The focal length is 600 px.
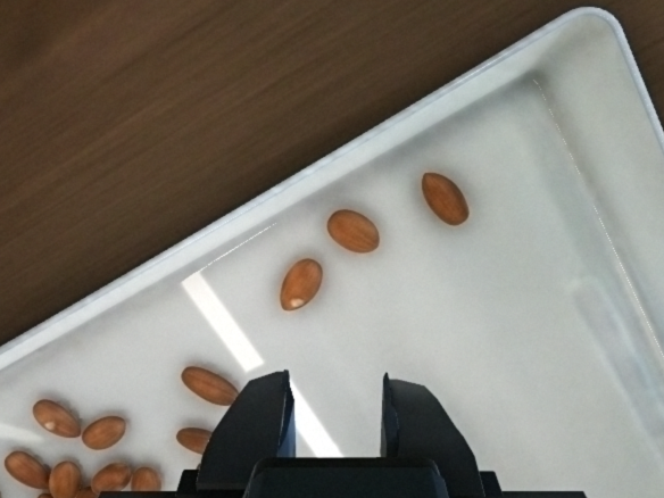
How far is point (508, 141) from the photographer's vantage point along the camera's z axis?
7.43 inches

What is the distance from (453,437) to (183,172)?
0.123 meters

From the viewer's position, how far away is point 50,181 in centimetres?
20.4

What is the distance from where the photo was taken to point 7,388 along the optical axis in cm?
23.3

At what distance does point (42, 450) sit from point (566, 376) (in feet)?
0.679

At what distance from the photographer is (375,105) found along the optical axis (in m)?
0.189

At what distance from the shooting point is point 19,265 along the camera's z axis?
21.6 centimetres

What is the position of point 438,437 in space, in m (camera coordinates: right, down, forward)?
(0.023, 0.040, 0.128)

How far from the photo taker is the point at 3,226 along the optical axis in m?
0.211

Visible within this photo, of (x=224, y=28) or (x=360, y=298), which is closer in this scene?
(x=224, y=28)

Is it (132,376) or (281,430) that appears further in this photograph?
(132,376)

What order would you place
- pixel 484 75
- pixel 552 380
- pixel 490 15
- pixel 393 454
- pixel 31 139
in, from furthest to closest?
1. pixel 552 380
2. pixel 31 139
3. pixel 490 15
4. pixel 484 75
5. pixel 393 454

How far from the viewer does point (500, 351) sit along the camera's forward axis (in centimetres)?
21.7

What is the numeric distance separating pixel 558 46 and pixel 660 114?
49 millimetres

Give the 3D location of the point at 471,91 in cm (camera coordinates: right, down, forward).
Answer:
(3.9, -4.4, 16.6)

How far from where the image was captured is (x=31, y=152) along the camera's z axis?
200 mm

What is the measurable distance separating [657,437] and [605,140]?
12.3 cm

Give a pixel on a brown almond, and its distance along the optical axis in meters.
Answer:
[212, 391], 0.221 meters
